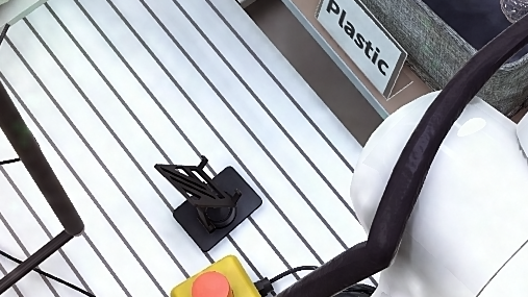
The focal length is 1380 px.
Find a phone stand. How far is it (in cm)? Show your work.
Pixel: (223, 192)
Edges: (172, 215), (230, 165)
Size in pixels = √((230 − 172)² + (215 − 165)²) = 77 px
Physical size ≈ 8.2 cm
Distance = focal length × physical size / size in pixels = 1380 × 8.2 / 77 = 147.0 cm
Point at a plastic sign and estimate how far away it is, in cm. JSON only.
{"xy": [360, 45], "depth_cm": 138.2}
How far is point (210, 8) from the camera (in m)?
1.61
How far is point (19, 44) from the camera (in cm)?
159.7
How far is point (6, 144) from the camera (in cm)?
153.9
